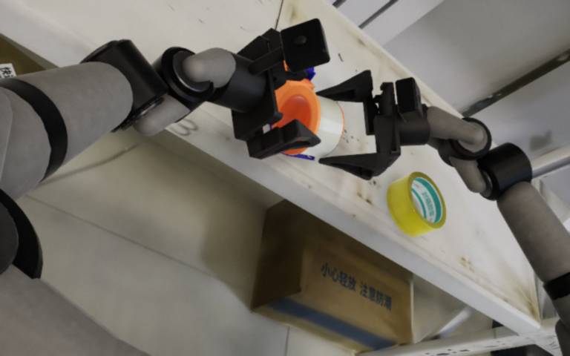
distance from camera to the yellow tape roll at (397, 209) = 32 inches
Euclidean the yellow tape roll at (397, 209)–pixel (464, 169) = 6 inches
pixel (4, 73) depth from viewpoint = 36 inches
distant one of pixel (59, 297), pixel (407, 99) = pixel (407, 99)
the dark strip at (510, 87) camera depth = 48 inches
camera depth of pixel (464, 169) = 27 inches
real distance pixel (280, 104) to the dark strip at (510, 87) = 29 inches
